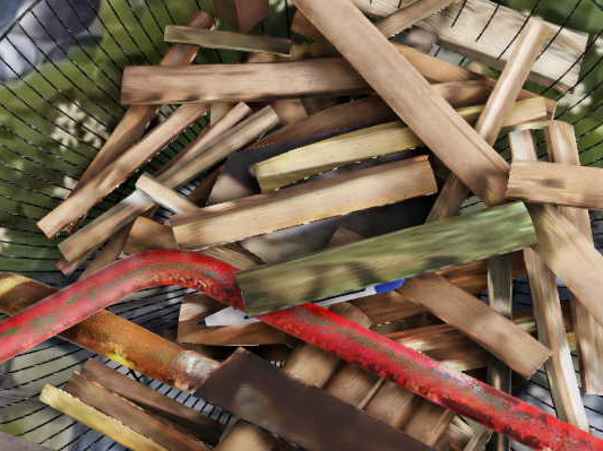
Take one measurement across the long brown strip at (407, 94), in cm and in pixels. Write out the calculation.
Physical span ≈ 3.0 cm
Opposite edges: (392, 109), (424, 78)
Apparent span = √((424 - 392)² + (109 - 78)²) = 45 px
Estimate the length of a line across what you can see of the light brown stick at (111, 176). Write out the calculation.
Physical span ≈ 13.9 cm
Opposite edges: (43, 232), (201, 104)
Apparent span = √((201 - 43)² + (232 - 104)²) = 203 px
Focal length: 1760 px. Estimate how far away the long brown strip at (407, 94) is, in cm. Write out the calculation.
Distance from the camera = focal length · physical span / apparent span = 1760 · 3.0 / 45 = 117.3 cm
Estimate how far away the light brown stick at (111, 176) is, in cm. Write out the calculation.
Distance from the camera = focal length · physical span / apparent span = 1760 · 13.9 / 203 = 120.5 cm
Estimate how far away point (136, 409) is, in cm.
112.3
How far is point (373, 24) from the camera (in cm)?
121.4
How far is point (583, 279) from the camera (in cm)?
107.8
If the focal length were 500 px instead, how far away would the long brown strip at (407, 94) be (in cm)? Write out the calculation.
Distance from the camera = focal length · physical span / apparent span = 500 · 3.0 / 45 = 33.3 cm
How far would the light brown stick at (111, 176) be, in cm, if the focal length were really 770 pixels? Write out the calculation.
Distance from the camera = focal length · physical span / apparent span = 770 · 13.9 / 203 = 52.7 cm
